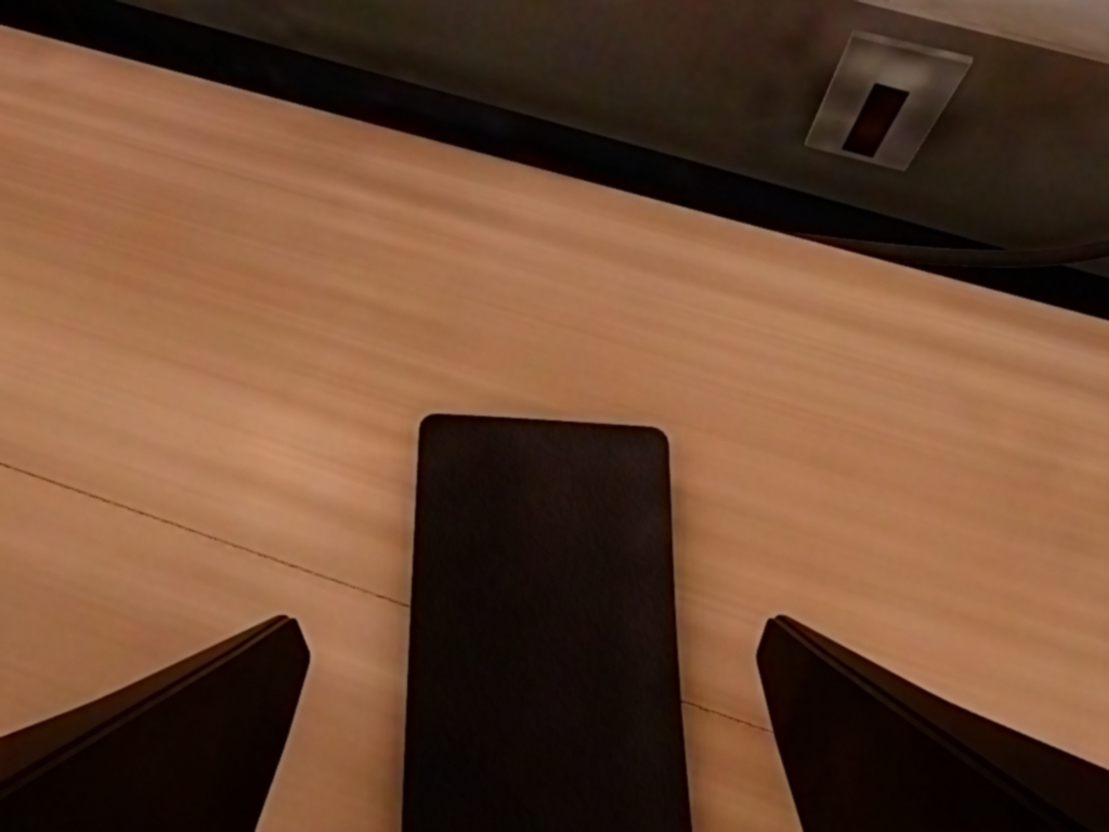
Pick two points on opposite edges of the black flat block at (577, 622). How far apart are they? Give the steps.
Real span ≈ 5.4 cm
Endpoints: (410, 622), (675, 622)
Apparent span = 675 - 410 = 265 px
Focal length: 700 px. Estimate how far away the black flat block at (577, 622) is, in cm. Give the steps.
Depth = focal length × real span / apparent span = 700 × 5.4 / 265 = 14.3 cm
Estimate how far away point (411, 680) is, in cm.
13.7
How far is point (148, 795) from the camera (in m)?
0.071
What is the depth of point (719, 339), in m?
0.203
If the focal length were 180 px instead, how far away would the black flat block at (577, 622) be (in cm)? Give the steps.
Depth = focal length × real span / apparent span = 180 × 5.4 / 265 = 3.7 cm
